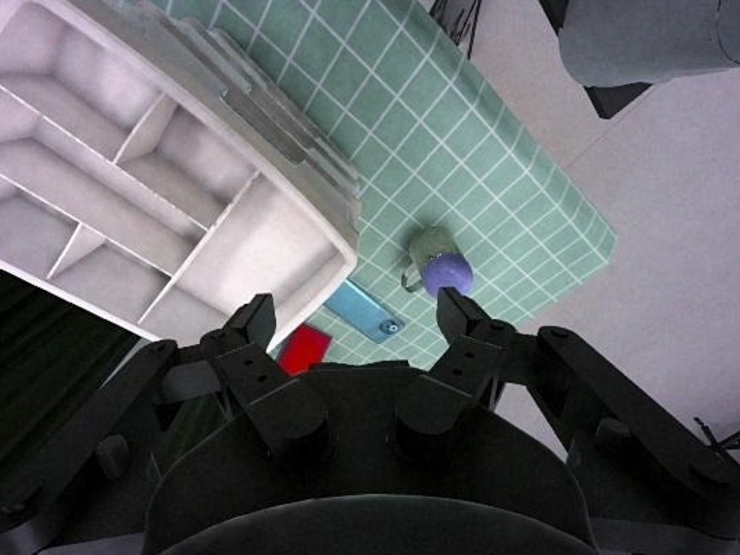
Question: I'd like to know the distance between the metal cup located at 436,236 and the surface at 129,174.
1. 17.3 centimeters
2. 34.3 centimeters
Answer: 2.

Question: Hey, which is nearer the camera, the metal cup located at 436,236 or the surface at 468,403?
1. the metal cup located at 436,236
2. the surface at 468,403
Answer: 2.

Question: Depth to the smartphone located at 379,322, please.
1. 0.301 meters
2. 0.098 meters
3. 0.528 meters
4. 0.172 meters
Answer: 3.

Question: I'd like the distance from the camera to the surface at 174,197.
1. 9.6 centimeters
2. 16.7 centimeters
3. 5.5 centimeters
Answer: 2.

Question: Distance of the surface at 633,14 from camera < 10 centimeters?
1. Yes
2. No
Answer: 2.

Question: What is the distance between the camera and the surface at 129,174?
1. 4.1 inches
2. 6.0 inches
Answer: 2.

